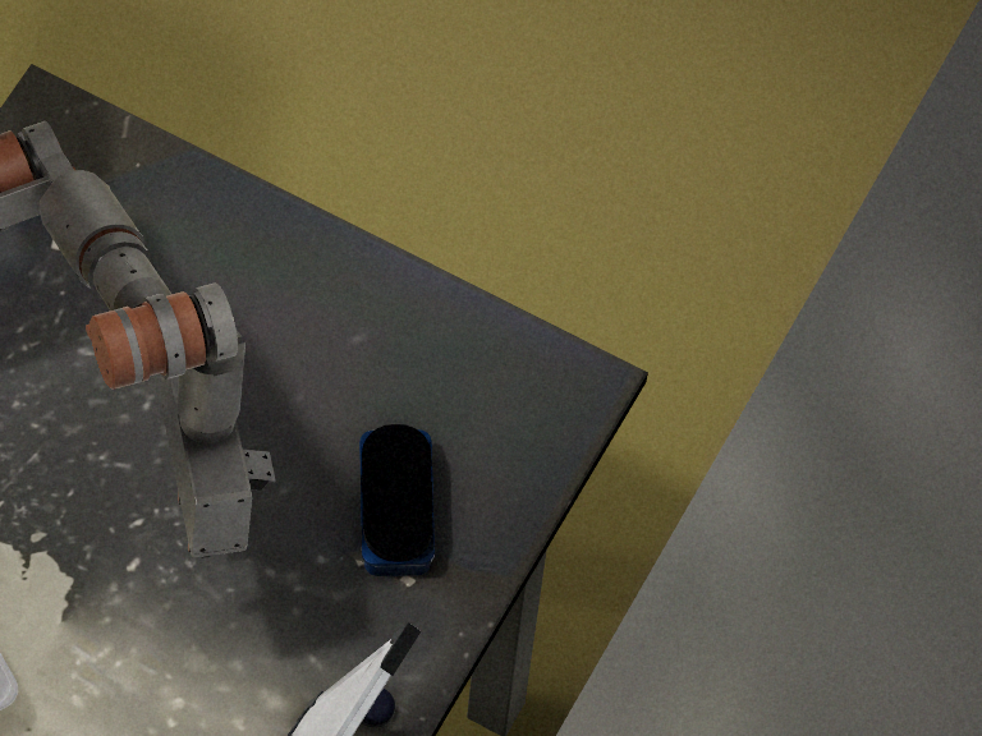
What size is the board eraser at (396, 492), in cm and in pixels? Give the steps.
Actual span ≈ 12.6 cm
Endpoints: (395, 424), (398, 576)
Apparent span = √((398 - 395)² + (576 - 424)²) = 152 px
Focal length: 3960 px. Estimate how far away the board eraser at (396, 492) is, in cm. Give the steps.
Distance = focal length · actual span / apparent span = 3960 · 12.6 / 152 = 328.3 cm
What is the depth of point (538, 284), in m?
4.25
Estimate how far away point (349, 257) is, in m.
3.42
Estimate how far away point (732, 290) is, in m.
4.26
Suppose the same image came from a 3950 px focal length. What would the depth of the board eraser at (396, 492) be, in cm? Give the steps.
Distance = focal length · actual span / apparent span = 3950 · 12.6 / 152 = 327.4 cm
